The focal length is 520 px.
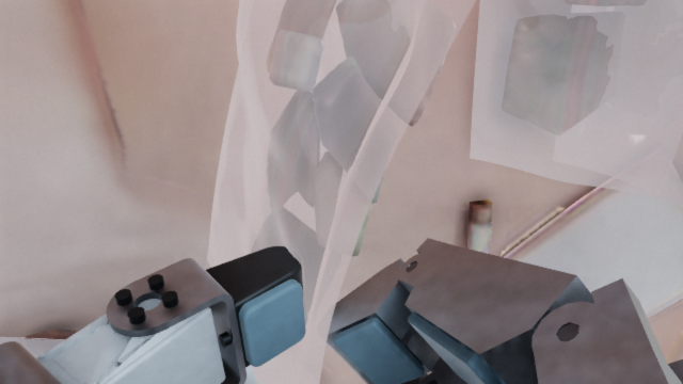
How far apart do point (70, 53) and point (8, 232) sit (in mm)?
108

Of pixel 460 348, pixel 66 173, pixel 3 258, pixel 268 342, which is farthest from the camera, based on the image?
pixel 3 258

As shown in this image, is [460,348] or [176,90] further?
[176,90]

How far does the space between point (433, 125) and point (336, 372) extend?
218mm

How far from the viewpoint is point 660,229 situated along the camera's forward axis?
35.5 centimetres

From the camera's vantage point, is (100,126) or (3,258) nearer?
(100,126)

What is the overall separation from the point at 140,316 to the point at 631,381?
3.82 inches

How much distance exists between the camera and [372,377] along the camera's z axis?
148mm

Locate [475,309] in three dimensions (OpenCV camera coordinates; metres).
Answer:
(0.028, 0.024, 0.108)

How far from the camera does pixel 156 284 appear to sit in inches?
5.03

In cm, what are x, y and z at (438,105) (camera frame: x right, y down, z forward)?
(5.0, -4.5, 27.1)

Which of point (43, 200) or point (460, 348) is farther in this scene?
point (43, 200)

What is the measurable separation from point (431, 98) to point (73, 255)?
210 mm

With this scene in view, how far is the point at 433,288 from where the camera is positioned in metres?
0.126

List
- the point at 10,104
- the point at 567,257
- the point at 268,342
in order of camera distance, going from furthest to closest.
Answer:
the point at 567,257
the point at 10,104
the point at 268,342

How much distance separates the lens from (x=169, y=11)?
218 mm

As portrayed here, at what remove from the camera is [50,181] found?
256 mm

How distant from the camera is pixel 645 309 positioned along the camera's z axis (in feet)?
1.350

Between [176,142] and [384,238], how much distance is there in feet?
0.448

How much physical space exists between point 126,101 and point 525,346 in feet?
0.678

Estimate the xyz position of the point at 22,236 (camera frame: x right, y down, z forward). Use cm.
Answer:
(-16.5, 2.3, 27.2)

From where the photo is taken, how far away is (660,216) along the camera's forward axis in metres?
0.346

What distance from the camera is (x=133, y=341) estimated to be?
0.391 ft
